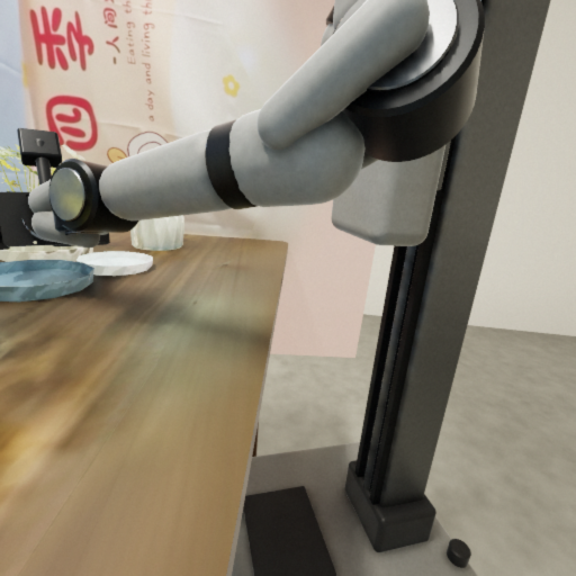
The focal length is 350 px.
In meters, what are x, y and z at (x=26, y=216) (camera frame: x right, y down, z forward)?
(-0.296, -0.081, 0.394)

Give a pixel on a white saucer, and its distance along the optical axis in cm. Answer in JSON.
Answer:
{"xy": [132, 259], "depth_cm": 61.3}

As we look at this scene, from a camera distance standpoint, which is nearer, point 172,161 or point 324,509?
point 172,161

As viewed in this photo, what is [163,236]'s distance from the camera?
2.281ft

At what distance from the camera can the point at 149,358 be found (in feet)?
1.016

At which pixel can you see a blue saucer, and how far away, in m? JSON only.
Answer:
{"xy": [25, 278], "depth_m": 0.474}

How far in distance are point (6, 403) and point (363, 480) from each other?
68.9cm

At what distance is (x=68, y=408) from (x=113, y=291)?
0.248 m

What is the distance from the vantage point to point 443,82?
0.183 m

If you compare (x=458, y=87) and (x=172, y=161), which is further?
(x=172, y=161)

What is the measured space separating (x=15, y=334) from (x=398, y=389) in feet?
1.820

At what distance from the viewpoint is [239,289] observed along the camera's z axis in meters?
0.510

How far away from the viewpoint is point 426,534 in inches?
28.01

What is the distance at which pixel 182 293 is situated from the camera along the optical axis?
0.477 m

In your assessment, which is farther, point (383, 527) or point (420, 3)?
point (383, 527)

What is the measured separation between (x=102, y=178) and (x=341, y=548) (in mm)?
778

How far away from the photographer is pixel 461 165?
50.0 centimetres

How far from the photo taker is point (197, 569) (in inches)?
5.89

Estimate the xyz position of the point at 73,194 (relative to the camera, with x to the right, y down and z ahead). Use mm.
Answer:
(-186, -82, 302)
